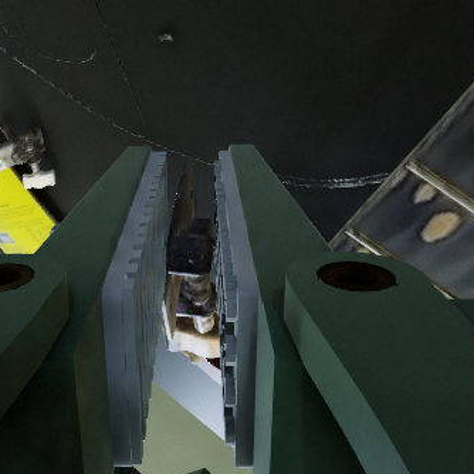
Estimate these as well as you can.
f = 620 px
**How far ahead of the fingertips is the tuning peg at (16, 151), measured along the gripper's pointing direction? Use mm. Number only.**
270

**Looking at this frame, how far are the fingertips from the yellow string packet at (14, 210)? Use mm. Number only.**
377

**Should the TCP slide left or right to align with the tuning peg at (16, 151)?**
left

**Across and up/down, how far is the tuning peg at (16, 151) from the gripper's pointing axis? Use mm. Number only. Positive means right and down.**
-116, 46

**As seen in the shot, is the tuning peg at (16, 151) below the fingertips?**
no

